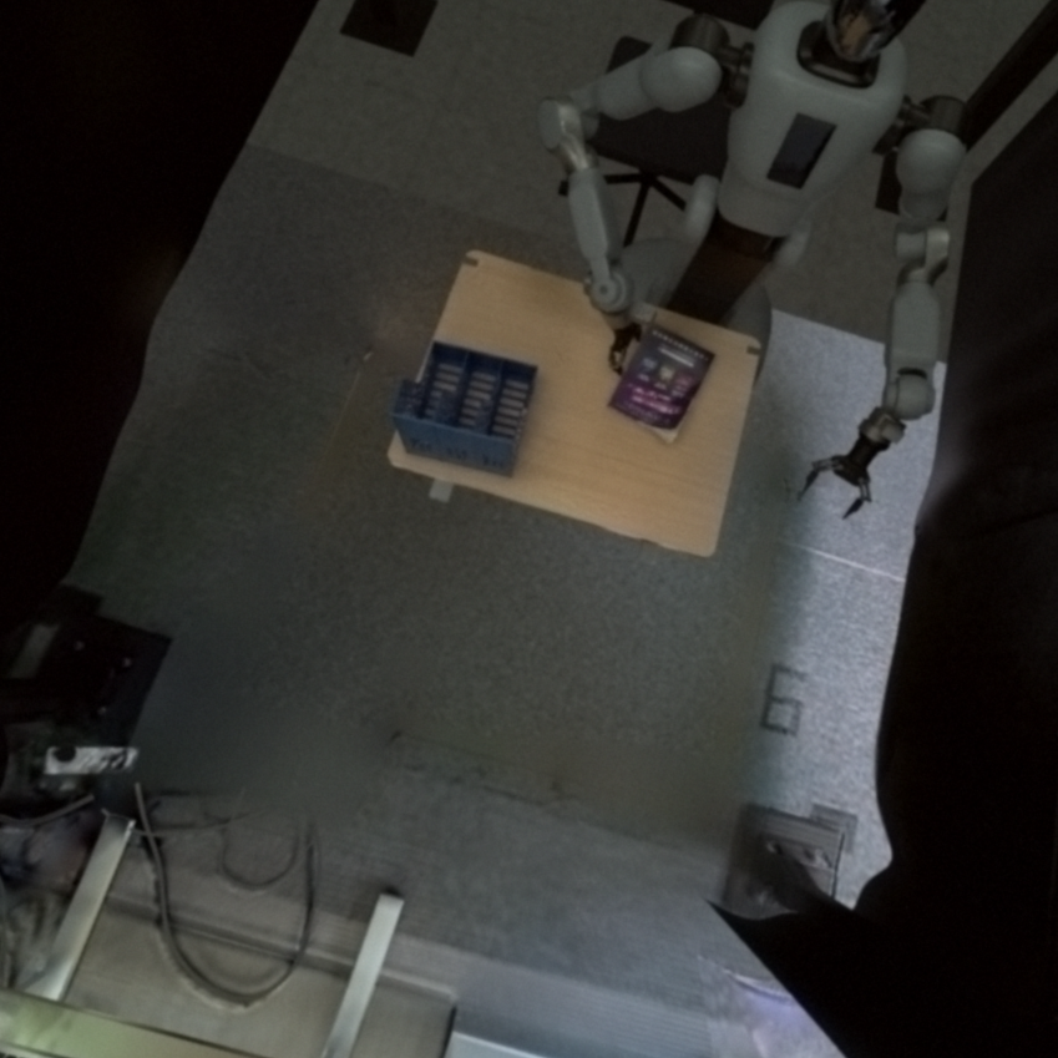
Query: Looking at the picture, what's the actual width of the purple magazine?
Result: 0.6 ft.
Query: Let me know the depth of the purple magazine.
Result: 6.1 ft.
